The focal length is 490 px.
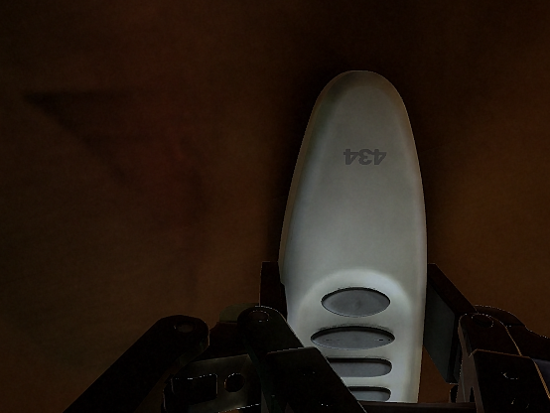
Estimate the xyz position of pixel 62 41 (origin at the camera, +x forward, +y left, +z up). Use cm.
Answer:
(15.0, 6.6, 5.1)

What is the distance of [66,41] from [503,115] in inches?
5.61

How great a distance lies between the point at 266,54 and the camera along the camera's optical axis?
154 millimetres

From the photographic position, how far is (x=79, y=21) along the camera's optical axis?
0.148 metres

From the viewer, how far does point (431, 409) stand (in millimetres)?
95

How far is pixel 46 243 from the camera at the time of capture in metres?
0.167

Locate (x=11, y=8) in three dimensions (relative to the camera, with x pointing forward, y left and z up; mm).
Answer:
(146, 81, 61)

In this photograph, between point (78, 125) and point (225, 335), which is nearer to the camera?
point (225, 335)

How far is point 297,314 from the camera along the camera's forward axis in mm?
148

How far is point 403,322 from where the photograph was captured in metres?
0.151

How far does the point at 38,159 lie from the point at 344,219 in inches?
4.01

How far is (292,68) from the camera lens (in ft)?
0.511

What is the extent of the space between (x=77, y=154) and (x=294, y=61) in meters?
0.077

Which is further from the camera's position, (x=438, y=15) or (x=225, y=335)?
(x=438, y=15)

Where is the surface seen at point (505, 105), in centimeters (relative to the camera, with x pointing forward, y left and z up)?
(16.3, -7.5, 3.3)

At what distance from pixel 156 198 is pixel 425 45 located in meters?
0.101

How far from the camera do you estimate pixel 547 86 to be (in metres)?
0.162

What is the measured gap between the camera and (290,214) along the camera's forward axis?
144mm

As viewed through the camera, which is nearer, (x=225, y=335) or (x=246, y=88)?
(x=225, y=335)

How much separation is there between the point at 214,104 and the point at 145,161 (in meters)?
0.030

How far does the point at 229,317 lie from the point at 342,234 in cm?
3.9
